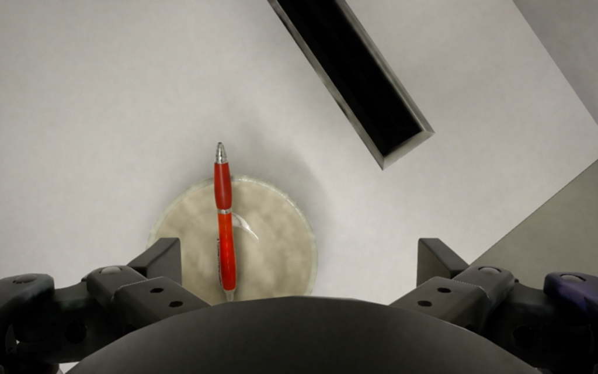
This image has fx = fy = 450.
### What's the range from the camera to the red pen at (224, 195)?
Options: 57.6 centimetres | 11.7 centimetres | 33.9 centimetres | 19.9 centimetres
33.9 centimetres

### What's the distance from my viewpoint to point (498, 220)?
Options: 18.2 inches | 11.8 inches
18.2 inches

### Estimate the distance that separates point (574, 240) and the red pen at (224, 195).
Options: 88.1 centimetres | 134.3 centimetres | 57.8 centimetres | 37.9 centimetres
57.8 centimetres

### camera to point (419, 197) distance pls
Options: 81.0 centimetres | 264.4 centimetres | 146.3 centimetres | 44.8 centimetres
44.8 centimetres

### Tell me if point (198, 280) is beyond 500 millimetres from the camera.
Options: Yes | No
No

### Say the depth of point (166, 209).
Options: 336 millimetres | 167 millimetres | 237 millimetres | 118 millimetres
336 millimetres

